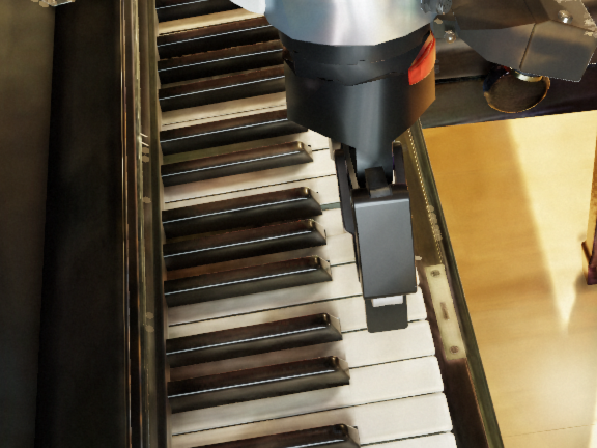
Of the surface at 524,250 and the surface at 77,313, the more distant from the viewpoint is the surface at 524,250.
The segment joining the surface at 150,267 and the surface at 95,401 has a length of 176mm.
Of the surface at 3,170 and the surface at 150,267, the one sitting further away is the surface at 150,267.
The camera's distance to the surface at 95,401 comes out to 489mm.
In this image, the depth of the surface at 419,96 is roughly 564mm.
